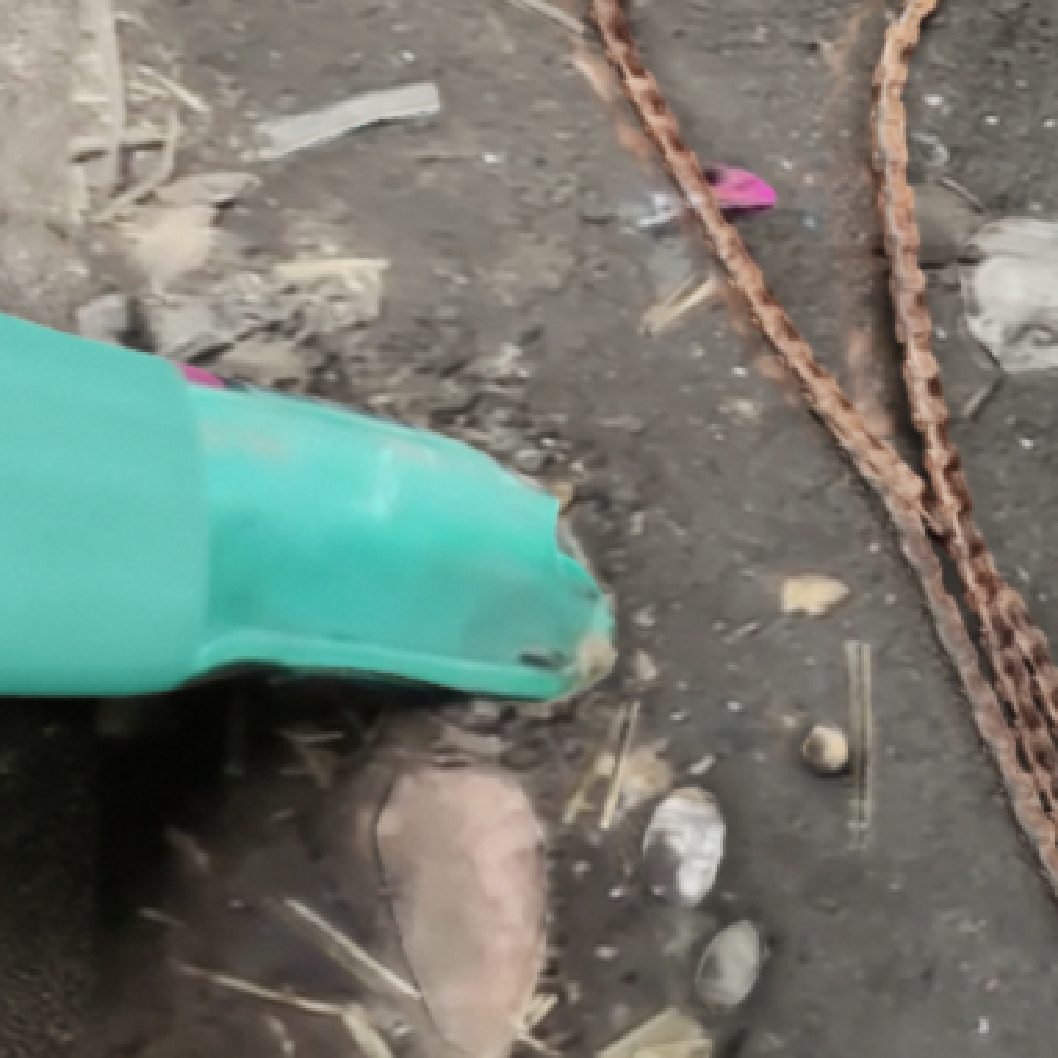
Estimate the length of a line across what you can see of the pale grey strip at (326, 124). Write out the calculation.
True size ≈ 5.8 cm
Edge pixels: (255, 148), (437, 89)
Apparent size = √((437 − 255)² + (148 − 89)²) = 191 px
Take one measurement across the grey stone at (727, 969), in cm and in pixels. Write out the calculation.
True size ≈ 2.7 cm
Edge pixels: (703, 1006), (758, 923)
Apparent size = √((758 − 703)² + (1006 − 923)²) = 100 px
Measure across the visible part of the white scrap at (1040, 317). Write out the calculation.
True size ≈ 4.7 cm
Edge pixels: (1037, 216), (1042, 373)
Apparent size = √((1042 − 1037)² + (373 − 216)²) = 157 px
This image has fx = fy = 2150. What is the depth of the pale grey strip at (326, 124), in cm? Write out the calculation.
Distance = focal length × true size ÷ apparent size = 2150 × 5.8 ÷ 191 = 65.3 cm
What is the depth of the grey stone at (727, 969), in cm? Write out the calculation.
Distance = focal length × true size ÷ apparent size = 2150 × 2.7 ÷ 100 = 58.0 cm
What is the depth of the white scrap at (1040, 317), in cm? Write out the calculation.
Distance = focal length × true size ÷ apparent size = 2150 × 4.7 ÷ 157 = 64.4 cm
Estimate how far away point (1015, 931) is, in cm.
59.6
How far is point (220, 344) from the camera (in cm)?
64.4
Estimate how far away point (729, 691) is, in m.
0.615
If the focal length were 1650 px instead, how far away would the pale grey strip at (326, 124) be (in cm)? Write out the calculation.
Distance = focal length × true size ÷ apparent size = 1650 × 5.8 ÷ 191 = 50.1 cm
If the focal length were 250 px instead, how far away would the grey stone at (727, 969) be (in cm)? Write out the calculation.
Distance = focal length × true size ÷ apparent size = 250 × 2.7 ÷ 100 = 6.8 cm
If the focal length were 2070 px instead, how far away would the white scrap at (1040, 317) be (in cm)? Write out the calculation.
Distance = focal length × true size ÷ apparent size = 2070 × 4.7 ÷ 157 = 62.0 cm
